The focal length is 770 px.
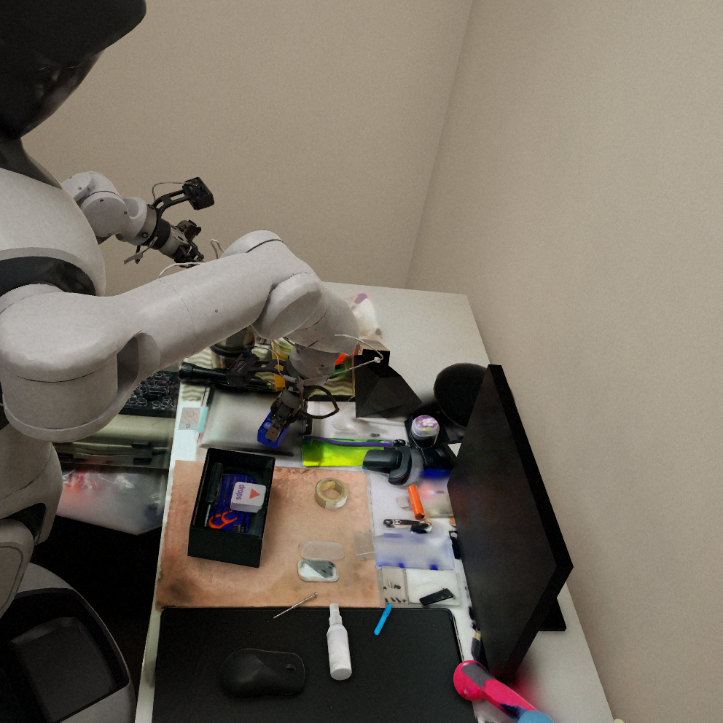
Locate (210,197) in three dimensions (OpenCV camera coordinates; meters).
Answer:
(-0.268, -0.291, 1.375)

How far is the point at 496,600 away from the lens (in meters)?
1.132

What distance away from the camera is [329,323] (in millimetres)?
1111

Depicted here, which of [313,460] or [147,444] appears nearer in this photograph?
[313,460]

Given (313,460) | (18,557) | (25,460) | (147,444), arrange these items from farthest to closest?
(147,444) → (313,460) → (18,557) → (25,460)

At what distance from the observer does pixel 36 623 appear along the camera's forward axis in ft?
5.312

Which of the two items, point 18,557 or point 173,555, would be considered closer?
point 18,557

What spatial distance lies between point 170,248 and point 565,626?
3.032ft

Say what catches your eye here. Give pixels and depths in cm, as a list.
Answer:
- black open box [263, 474]: 132.7 cm
- tan-pink mat [361, 580]: 124.8 cm
- black computer mouse [267, 666]: 107.0 cm
- clear plastic container [311, 556]: 126.7 cm
- masking tape roll [330, 501]: 134.0 cm
- black monitor [509, 512]: 110.6 cm

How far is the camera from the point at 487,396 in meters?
1.231

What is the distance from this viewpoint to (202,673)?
1.085 meters

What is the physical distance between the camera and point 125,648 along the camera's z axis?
1.876m

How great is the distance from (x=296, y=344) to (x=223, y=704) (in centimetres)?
53.9

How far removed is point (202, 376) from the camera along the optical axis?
60.57 inches

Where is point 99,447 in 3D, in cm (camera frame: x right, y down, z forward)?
(-55.6, 18.3, 164.5)

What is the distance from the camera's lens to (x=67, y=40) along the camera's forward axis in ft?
2.490

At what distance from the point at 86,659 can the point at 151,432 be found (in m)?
0.482

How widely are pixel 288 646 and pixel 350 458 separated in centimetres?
40.7
